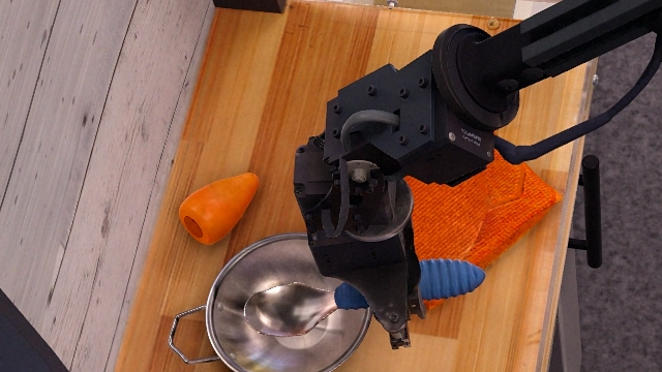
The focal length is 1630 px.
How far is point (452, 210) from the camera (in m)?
0.980
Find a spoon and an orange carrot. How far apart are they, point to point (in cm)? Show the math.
Spoon: at (297, 298), depth ≈ 92.2 cm
Orange carrot: at (218, 217), depth ≈ 98.0 cm
Offset in the image plane ≈ 6.6 cm
Depth offset = 98.0 - 92.2 = 5.8 cm
Straight-line distance = sqrt(offset in the image plane^2 + depth offset^2) = sqrt(6.6^2 + 5.8^2) = 8.8 cm
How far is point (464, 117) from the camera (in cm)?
69.5
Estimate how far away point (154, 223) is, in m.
1.017
